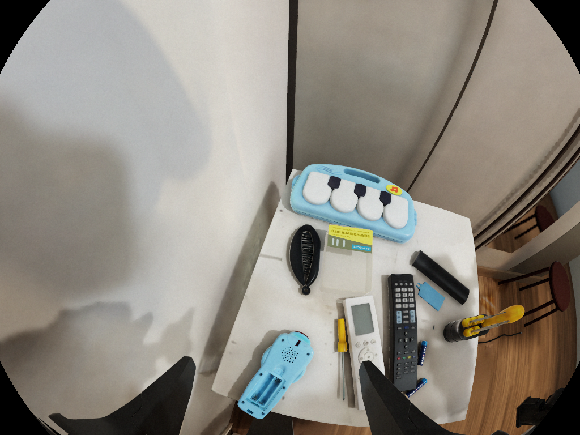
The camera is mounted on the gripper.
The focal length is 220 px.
Query: How far into the scene is the black hair clip at (295,242), counting from the camera? [cm] A rough figure will do. Write numbers in words.
Result: Forty centimetres.
Query: Find the depth of the dark red stool at (524,288). [cm] A rough figure will do. Write numbers in words.
Result: Ninety-two centimetres.
Query: What is the depth value of the blue toy piano at (323,182)? [cm] A rough figure will do. Write numbers in words.
Result: Forty-four centimetres.
Query: What is the depth value of the clear plastic case at (346,260)? [cm] A rough figure will do. Write numbers in words.
Result: Thirty-six centimetres.
Query: Work out which of the black elongated bar at (435,269) and the blue toy phone at (260,395) is closer to the camera.
Result: The blue toy phone.
Query: Distance of the black tv remote at (399,370) from camera < 20 centimetres? Reply YES or NO.
Result: NO.
Query: If I'm looking through this camera, how far away is the point at (255,164)? [cm] A rough figure will do. Write numbers in words.
Result: Forty-four centimetres.
